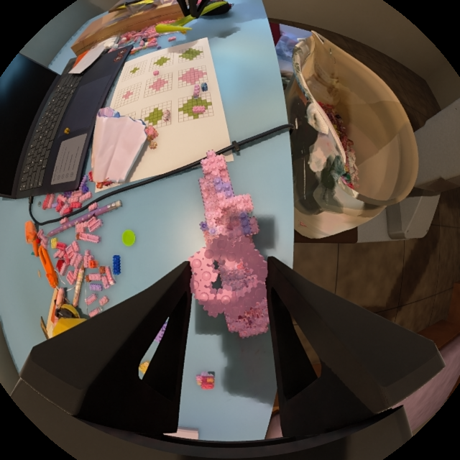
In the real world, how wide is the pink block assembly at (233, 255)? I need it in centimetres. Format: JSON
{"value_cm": 3.6}
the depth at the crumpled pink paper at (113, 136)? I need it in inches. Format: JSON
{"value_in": 7.8}
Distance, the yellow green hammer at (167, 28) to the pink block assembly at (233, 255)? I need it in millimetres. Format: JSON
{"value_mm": 340}
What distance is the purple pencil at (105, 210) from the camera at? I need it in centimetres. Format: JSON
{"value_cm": 20.1}
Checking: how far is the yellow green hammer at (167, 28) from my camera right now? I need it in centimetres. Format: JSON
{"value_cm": 16.0}
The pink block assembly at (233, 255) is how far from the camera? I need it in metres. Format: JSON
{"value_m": 0.086}
